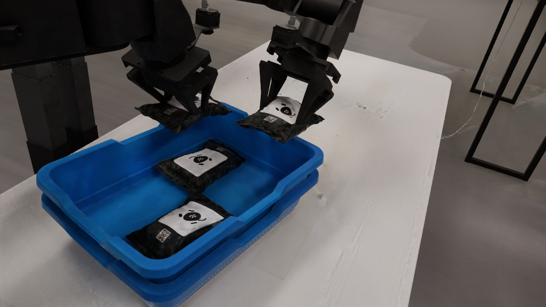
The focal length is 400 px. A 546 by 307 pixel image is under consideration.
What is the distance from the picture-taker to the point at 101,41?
407 mm

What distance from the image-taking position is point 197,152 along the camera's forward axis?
2.086 ft

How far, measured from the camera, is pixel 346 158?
790 millimetres

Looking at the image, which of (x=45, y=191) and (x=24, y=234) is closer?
(x=45, y=191)

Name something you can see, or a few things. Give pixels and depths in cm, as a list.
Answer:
- blue bin (138, 284): 40.3 cm
- black packet (194, 173): 59.1 cm

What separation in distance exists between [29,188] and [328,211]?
1.517 feet

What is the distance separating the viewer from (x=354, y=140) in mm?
853

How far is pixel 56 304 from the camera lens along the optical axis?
0.459 m

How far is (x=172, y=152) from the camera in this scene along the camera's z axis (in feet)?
2.095

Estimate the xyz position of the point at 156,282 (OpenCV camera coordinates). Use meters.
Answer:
(-0.120, 0.133, 0.415)

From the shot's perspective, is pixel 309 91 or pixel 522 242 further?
pixel 522 242

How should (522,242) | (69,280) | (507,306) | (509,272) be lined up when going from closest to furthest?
(69,280), (507,306), (509,272), (522,242)

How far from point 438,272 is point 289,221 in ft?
3.892

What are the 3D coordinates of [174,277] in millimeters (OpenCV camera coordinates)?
(-103, 131, 423)

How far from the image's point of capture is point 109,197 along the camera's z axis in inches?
22.19

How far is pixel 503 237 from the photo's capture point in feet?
5.867

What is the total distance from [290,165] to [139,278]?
0.290 metres

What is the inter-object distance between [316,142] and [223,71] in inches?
15.10
